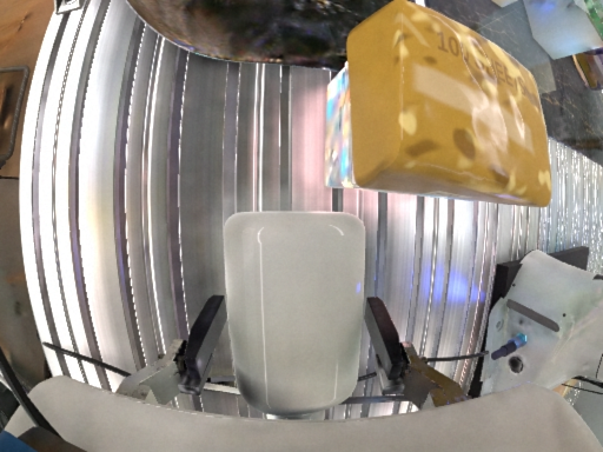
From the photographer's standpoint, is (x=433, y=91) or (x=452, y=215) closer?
(x=433, y=91)

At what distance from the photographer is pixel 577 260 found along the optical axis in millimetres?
328

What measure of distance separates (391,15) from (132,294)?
238mm

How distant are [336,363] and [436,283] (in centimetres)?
15.8

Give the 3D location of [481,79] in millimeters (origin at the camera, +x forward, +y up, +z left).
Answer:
(98, 67, -82)

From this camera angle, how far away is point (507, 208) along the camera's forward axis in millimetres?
270

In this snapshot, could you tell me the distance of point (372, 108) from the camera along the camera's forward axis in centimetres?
11.2

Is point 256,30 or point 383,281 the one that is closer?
point 256,30

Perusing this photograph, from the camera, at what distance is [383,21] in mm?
100

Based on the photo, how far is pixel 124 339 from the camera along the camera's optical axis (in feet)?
0.571

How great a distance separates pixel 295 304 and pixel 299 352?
0.086ft

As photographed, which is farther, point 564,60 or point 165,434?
point 564,60

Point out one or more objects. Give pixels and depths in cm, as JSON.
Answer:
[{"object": "mottled yellow-brown package", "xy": [465, 123], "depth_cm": 9.6}]

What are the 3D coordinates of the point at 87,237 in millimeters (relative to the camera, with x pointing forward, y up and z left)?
(162, -8, 154)

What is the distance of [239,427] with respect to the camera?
0.066 m

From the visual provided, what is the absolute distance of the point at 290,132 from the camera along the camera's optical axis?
0.670 feet

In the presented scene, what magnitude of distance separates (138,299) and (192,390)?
0.338 feet

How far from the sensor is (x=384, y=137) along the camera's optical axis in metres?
0.104
